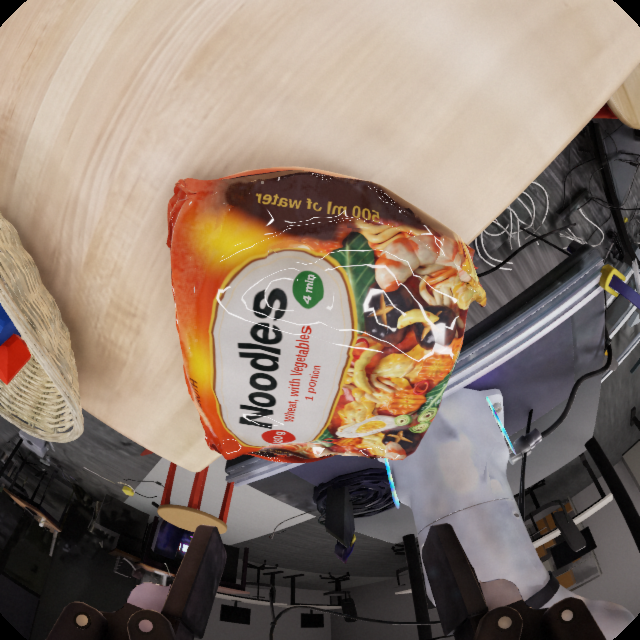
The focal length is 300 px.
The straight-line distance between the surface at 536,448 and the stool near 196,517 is 1323 mm.
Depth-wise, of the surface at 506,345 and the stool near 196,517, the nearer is the surface at 506,345.
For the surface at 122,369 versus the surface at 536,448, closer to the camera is the surface at 122,369.
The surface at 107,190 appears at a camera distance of 114 mm.
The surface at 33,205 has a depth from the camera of 111 mm.
